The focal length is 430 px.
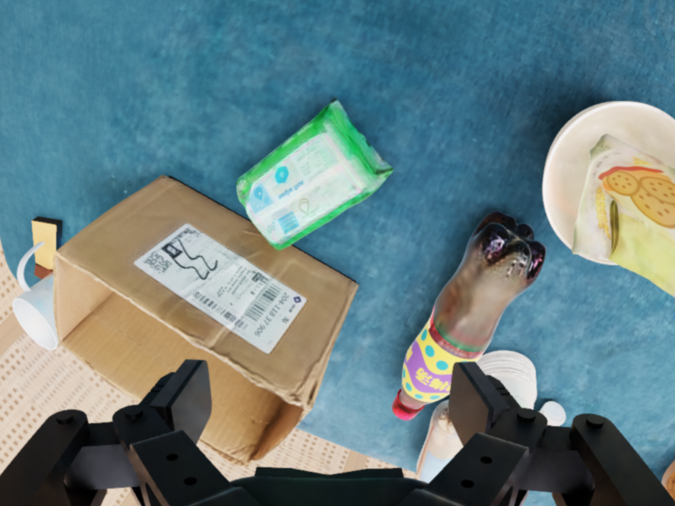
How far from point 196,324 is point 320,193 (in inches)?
5.60

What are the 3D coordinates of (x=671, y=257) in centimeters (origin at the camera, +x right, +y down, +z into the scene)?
(21.5, -0.2, 22.1)

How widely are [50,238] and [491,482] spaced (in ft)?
2.09

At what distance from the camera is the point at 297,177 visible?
346 millimetres

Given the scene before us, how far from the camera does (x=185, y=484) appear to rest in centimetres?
6.7

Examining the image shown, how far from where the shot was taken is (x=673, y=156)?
0.25m

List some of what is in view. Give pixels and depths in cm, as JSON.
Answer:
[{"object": "snack bag", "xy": [659, 217], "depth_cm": 22.6}, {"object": "cardboard box", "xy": [131, 261], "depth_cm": 32.7}, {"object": "mug", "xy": [35, 311], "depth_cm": 52.6}, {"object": "green wet wipes packet", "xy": [307, 171], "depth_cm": 34.1}]

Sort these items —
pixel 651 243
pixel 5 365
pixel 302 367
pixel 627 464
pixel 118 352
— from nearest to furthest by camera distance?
pixel 627 464 < pixel 651 243 < pixel 302 367 < pixel 118 352 < pixel 5 365

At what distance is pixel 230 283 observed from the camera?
0.36m

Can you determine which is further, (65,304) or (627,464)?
(65,304)

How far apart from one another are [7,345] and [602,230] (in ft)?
3.72

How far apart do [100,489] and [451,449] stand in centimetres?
43.4

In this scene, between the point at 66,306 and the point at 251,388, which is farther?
the point at 251,388

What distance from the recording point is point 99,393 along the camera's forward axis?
3.113 ft

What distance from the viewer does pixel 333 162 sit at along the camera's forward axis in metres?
0.33

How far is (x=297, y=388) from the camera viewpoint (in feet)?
1.02

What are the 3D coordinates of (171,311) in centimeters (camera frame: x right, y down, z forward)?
(-12.7, 4.4, 31.2)

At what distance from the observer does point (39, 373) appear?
0.84 metres
